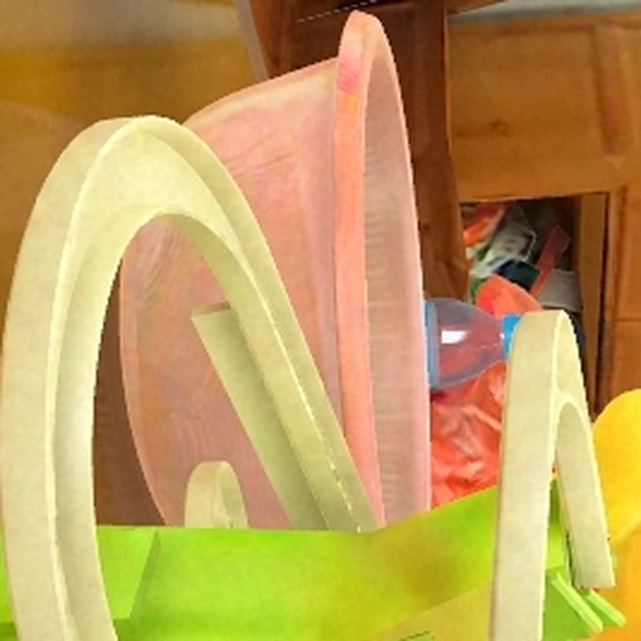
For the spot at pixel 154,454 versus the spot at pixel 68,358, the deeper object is the spot at pixel 154,454.
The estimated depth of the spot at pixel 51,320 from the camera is fifteen centimetres.
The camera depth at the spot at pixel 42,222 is sixteen centimetres.
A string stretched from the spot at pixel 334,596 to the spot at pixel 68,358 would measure nine centimetres.
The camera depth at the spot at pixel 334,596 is twenty-three centimetres.
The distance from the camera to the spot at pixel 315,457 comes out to twenty-five centimetres.
